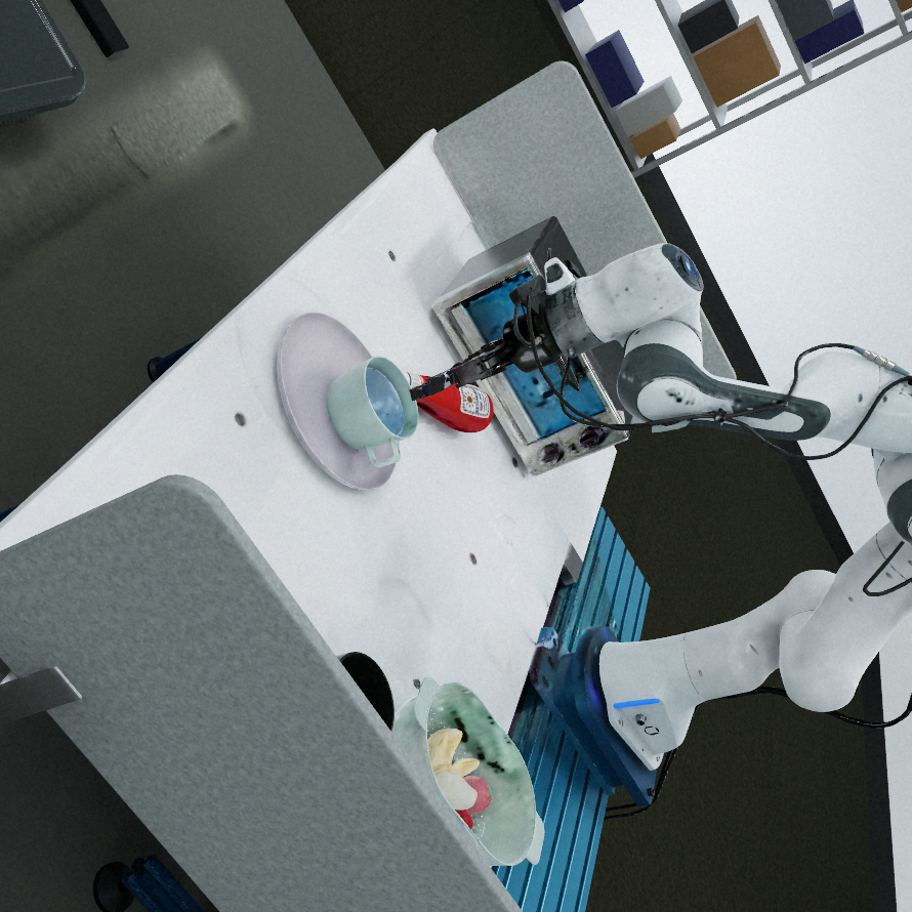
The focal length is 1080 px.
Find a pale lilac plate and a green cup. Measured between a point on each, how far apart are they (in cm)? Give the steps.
Pale lilac plate: pixel (315, 353), depth ≈ 156.4 cm
Green cup: pixel (346, 404), depth ≈ 151.0 cm
Offset across the image ≈ 9.1 cm
Depth offset = 156.4 - 151.0 = 5.4 cm
Distance = √(offset across the image² + depth offset²) = √(9.1² + 5.4²) = 10.6 cm
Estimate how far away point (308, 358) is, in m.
1.546
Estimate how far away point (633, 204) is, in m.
2.085
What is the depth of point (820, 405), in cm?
130.5
